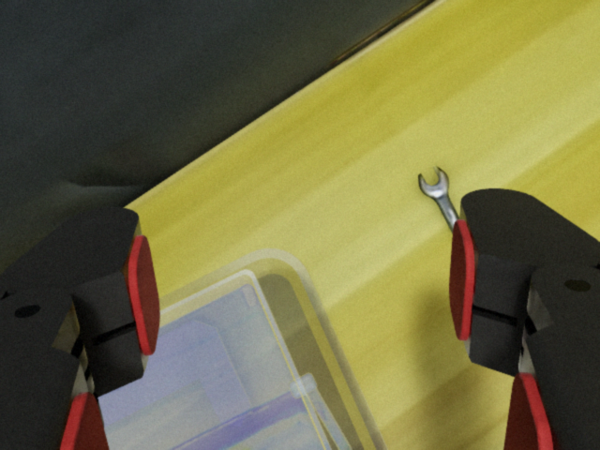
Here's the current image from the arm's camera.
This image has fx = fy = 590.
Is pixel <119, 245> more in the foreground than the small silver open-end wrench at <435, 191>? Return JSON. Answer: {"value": true}
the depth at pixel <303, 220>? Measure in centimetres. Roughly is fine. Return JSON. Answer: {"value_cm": 40}
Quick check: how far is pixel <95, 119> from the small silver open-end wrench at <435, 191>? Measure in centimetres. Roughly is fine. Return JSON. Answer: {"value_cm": 22}
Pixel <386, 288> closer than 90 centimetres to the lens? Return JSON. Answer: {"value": true}
